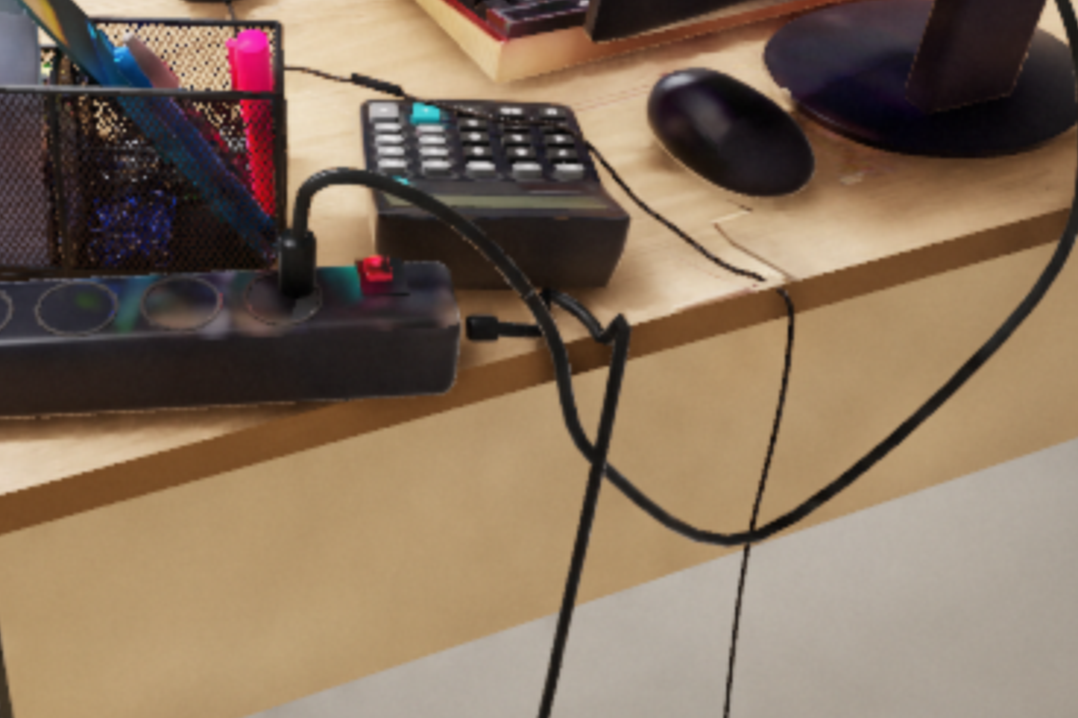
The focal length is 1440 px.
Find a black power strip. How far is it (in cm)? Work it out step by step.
Pixel: (1, 359)
Opposite edges: (120, 275), (128, 412)
Apparent span = sqrt((128 - 120)**2 + (412 - 275)**2) = 137 px
Actual span ~ 5.8 cm
Distance from the camera = focal length * actual span / apparent span = 1440 * 5.8 / 137 = 61.0 cm
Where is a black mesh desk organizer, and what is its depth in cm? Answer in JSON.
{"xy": [209, 247], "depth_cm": 69.8}
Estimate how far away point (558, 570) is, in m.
0.939
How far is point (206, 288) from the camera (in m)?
0.612
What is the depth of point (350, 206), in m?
0.733
